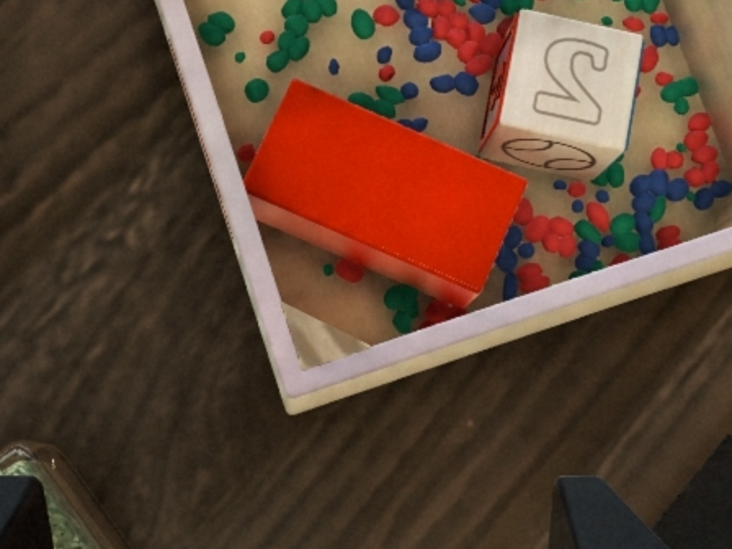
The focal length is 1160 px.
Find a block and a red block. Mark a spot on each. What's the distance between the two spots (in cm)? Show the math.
Block: at (592, 84), depth: about 27.2 cm
Red block: at (327, 156), depth: about 26.4 cm
Difference in the image plane: about 6.4 cm
Depth difference = 27.2 - 26.4 = 0.8 cm
Distance = sqrt(difference in the image plane^2 + depth difference^2) = sqrt(6.4^2 + 0.8^2) = 6.4 cm
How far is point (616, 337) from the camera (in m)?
0.298
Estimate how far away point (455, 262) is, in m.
0.262
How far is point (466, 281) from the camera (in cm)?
26.1
